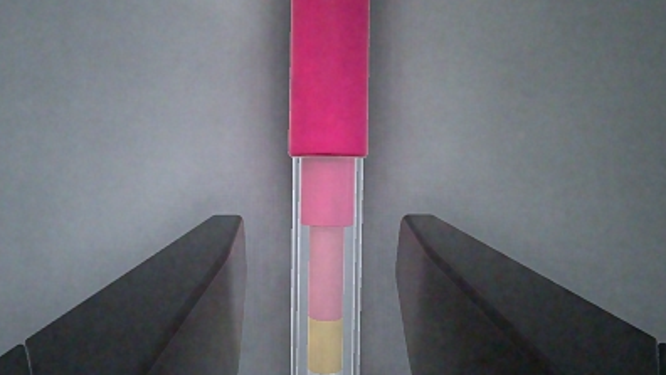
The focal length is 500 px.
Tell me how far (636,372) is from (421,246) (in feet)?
0.09

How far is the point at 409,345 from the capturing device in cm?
6.3

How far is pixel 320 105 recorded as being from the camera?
0.228 feet

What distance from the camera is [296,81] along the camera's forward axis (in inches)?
2.82

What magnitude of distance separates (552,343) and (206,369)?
0.03 meters

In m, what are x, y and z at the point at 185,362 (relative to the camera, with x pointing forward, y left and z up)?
(0.041, 0.013, -0.015)

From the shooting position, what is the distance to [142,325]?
38 mm

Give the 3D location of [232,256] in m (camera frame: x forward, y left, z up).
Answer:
(0.057, 0.012, -0.008)

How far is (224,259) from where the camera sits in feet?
0.17

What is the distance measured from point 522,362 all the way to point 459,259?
0.64 inches

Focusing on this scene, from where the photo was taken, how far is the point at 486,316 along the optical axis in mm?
43

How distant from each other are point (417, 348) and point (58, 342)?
0.131 ft

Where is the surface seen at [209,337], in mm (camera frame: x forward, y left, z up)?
(48, 12, -15)

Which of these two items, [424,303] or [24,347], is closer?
[24,347]

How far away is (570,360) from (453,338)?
15 millimetres

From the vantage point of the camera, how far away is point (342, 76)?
0.229 feet

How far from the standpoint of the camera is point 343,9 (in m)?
0.07

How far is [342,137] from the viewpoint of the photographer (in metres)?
0.07
